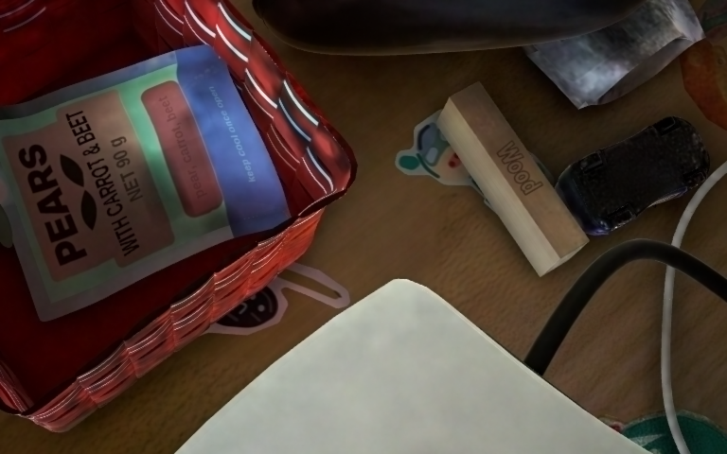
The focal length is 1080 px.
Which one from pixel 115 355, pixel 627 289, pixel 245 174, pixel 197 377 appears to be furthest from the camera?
pixel 627 289

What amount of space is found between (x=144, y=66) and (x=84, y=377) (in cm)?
11.7

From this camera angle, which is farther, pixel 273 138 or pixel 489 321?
pixel 489 321

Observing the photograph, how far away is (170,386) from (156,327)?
0.233 ft

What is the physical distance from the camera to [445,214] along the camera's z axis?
0.432 metres

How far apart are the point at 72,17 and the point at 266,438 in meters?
0.285

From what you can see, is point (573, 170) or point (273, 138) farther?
point (573, 170)

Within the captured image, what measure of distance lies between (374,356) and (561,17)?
26.2 cm

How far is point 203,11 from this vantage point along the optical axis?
1.186ft

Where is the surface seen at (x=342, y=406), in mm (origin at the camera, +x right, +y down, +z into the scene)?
(-3, 25, 152)

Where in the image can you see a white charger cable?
(669, 284)

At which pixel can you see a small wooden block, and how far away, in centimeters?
[526,192], 41.2 centimeters

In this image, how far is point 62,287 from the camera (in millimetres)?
387

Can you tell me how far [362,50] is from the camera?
0.409 meters

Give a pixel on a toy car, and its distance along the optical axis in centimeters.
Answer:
(607, 200), 41.6 centimeters

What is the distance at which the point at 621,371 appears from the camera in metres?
0.422

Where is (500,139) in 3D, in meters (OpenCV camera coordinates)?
(0.053, -0.034, 0.417)

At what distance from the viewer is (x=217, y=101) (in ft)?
1.193

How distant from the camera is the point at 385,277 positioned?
0.420 meters

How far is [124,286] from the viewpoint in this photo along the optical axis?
382 millimetres
